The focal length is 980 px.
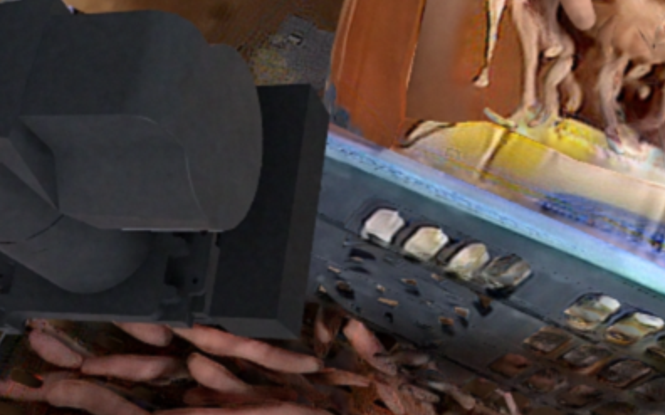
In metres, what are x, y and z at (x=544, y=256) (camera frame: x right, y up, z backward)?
(0.107, -0.025, -0.499)

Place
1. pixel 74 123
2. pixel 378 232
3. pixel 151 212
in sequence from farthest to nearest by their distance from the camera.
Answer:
pixel 378 232
pixel 151 212
pixel 74 123

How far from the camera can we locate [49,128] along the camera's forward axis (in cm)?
27.5

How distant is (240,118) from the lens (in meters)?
0.310

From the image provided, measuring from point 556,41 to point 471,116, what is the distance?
0.273ft

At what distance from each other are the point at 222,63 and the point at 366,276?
12.41 inches

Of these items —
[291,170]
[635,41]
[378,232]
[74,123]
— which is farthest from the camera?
[635,41]

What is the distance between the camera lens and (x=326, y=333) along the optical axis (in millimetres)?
661

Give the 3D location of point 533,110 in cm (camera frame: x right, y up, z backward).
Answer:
(12.7, 6.2, -63.1)

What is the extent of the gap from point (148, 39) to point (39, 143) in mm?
45

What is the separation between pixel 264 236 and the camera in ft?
1.116

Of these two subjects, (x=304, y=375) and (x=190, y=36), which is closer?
(x=190, y=36)

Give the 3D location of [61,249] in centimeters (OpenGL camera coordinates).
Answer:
(-9.9, -1.5, -35.1)

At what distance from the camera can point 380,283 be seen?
59.6cm

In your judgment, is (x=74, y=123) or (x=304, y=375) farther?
(x=304, y=375)

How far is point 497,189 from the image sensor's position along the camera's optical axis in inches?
20.74

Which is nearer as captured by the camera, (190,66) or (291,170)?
(190,66)

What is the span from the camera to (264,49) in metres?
0.827

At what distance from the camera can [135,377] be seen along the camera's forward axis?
0.659 metres

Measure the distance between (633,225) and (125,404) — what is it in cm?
33.4

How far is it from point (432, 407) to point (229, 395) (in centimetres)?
16.2

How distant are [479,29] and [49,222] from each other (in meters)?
0.395

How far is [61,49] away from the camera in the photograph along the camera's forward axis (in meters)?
0.279
